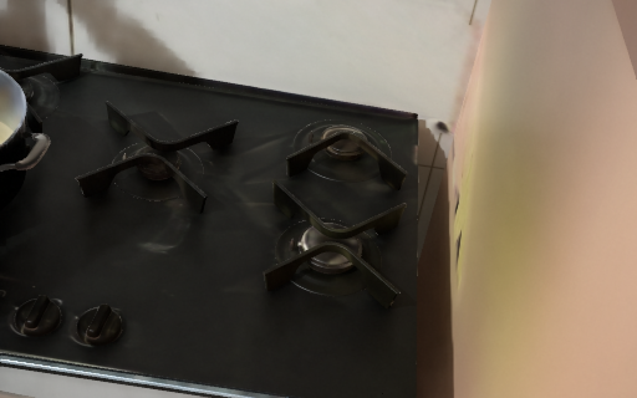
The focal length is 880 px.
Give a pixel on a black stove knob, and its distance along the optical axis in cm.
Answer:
[88, 326], 106.9 cm

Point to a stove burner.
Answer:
(164, 175)

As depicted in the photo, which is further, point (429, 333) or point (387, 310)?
point (429, 333)

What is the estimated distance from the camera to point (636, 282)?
1.973ft

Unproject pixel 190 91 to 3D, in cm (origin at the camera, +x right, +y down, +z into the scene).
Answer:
(-21.2, -17.9, 147.0)

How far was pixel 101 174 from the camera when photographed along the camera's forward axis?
1.243m

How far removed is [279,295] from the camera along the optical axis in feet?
3.806

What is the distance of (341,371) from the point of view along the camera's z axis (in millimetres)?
1081

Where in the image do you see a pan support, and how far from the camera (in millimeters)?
[90,180], 1236 millimeters

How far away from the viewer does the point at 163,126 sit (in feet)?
4.572

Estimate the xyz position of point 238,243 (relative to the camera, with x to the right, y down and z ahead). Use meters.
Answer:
(-0.111, 0.061, 1.222)

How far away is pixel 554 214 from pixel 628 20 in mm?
204

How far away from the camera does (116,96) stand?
56.55 inches

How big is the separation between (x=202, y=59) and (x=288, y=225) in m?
0.378

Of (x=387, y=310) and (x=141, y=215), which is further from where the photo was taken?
(x=141, y=215)

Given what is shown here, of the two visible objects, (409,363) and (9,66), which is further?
(9,66)

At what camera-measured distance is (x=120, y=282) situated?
1.144 m

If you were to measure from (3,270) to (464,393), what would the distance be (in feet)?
1.998

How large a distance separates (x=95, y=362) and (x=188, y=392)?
0.381 feet

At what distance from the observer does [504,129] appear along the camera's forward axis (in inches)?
43.80
